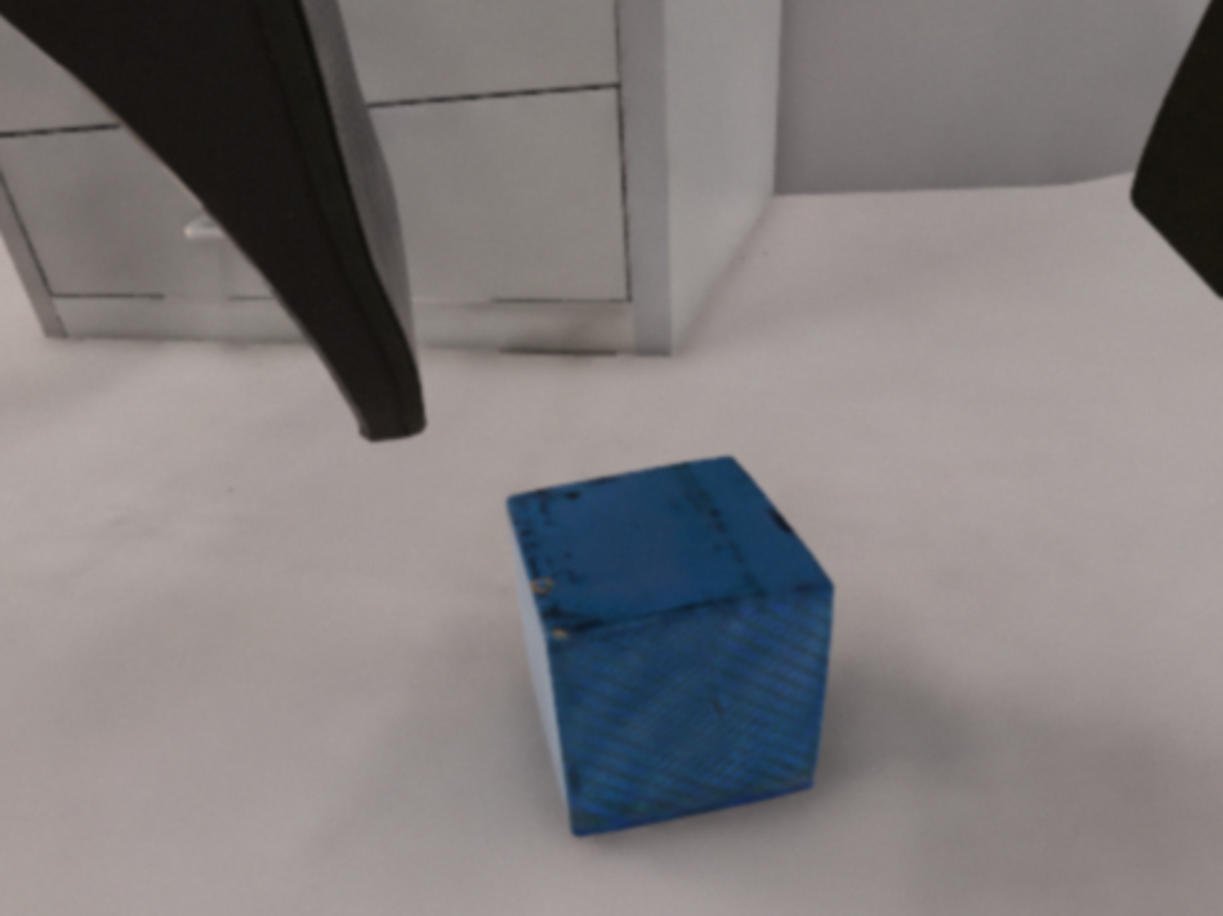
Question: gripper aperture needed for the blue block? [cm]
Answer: 6.0 centimeters.

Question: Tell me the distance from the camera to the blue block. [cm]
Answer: 15.7 centimeters.

